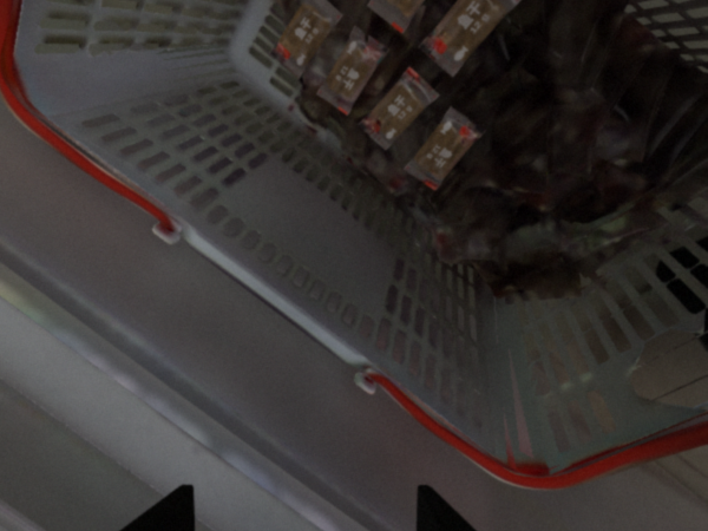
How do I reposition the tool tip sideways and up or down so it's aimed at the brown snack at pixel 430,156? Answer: right by 0.100 m / up by 0.103 m
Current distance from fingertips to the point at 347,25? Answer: about 0.360 m
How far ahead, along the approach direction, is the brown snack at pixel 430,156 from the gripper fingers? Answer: about 0.278 m
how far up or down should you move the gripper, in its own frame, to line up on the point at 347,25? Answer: up by 0.223 m
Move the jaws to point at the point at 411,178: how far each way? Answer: right by 0.089 m / up by 0.081 m
